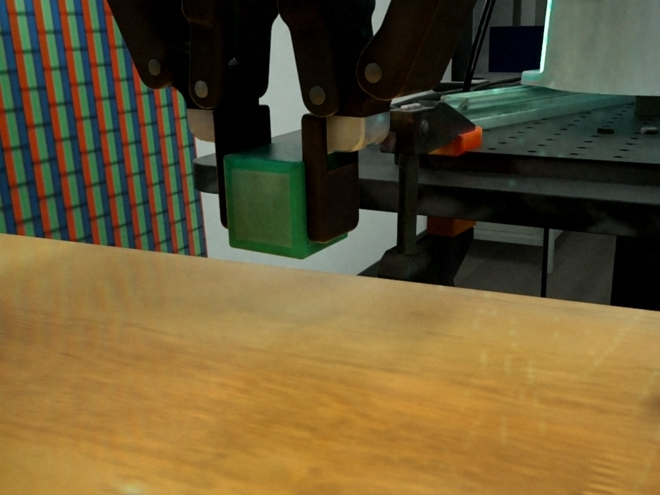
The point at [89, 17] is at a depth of 41 inches.
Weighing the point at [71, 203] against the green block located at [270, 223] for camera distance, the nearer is the green block located at [270, 223].
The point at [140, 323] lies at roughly 10 inches from the camera.
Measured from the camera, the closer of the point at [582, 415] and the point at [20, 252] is the point at [582, 415].
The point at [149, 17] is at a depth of 10 inches.
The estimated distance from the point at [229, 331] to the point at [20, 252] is 5 inches.
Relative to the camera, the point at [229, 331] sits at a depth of 10 inches.
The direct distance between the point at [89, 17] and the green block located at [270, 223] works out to 36 inches.
